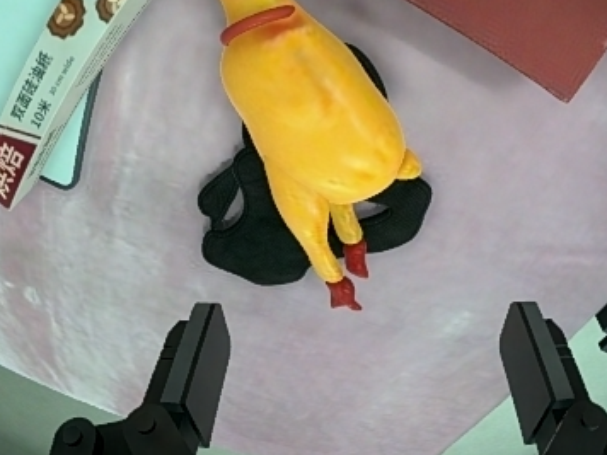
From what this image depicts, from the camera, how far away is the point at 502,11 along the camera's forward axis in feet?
0.602

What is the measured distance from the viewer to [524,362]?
4.10 inches

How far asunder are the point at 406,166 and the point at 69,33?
0.212 m

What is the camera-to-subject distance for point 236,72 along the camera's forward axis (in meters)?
0.211

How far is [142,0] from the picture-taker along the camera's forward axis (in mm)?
232

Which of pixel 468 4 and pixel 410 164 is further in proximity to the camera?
pixel 410 164

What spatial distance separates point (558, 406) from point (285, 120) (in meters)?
0.171

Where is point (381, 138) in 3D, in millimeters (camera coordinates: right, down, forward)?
(37, -44, 212)

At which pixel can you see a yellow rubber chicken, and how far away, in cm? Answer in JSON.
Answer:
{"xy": [266, 48], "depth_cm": 19.6}

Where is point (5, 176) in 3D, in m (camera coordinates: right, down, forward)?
(-0.225, -0.042, 0.282)

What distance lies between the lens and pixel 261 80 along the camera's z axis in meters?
0.204

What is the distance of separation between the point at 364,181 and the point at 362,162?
0.012m

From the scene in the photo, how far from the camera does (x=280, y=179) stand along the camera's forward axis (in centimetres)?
24.1

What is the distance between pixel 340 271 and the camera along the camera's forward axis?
27.5 cm

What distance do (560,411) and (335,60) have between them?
0.171 metres

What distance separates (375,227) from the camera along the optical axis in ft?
1.034

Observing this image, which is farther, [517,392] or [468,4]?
[468,4]

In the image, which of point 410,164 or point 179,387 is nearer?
point 179,387
